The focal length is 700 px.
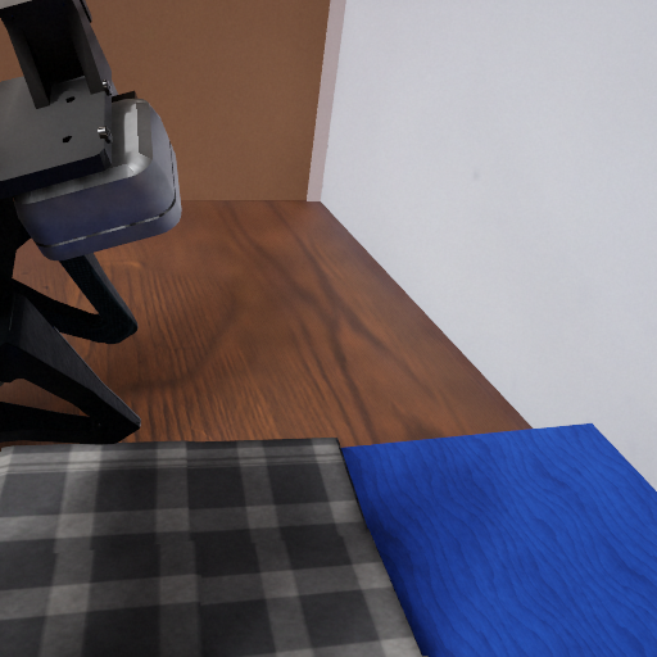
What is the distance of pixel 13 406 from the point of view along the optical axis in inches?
9.72

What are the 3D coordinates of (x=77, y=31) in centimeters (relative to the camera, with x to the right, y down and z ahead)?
(-6.8, -8.1, 19.2)

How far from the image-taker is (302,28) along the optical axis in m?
0.89

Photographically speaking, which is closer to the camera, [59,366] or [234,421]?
[59,366]

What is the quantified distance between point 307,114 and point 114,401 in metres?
0.77

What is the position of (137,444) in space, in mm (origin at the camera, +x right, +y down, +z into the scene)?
(-94, 57, 347)

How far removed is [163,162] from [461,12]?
0.55 metres

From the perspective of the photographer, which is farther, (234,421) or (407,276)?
(407,276)

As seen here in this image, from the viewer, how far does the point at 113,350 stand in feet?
2.05

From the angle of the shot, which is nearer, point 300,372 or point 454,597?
point 454,597

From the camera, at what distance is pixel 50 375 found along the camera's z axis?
21.8 centimetres

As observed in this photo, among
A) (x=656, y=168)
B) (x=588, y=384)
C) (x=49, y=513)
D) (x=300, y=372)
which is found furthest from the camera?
(x=300, y=372)

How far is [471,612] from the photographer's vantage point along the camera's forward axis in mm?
297

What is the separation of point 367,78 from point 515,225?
34.4cm

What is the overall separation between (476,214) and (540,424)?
20.3cm

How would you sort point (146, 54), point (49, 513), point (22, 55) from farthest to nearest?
1. point (146, 54)
2. point (49, 513)
3. point (22, 55)

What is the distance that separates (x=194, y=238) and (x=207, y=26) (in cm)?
25.6

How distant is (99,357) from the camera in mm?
614

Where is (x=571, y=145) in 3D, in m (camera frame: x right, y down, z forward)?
(0.186, -0.140, 0.537)

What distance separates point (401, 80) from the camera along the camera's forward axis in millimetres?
776

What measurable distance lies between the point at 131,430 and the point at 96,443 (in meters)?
0.01

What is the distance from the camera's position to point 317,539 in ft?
1.01

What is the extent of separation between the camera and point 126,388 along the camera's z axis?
581mm
